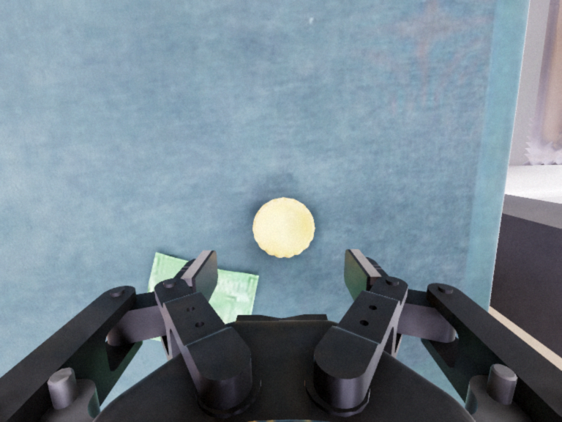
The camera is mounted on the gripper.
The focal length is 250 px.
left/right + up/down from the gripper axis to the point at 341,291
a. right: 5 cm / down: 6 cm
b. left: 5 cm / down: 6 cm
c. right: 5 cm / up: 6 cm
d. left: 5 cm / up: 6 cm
a
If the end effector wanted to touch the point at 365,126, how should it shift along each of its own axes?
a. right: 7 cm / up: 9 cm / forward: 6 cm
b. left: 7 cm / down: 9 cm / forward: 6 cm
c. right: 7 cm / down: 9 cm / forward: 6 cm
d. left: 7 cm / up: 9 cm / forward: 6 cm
a
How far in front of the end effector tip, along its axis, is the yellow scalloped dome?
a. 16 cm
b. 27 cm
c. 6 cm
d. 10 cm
c
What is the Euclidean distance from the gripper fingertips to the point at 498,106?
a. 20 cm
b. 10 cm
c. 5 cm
a
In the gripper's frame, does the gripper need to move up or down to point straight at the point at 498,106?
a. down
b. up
b
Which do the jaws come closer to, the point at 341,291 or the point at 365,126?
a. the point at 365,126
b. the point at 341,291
b
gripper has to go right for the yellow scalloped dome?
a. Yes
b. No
a
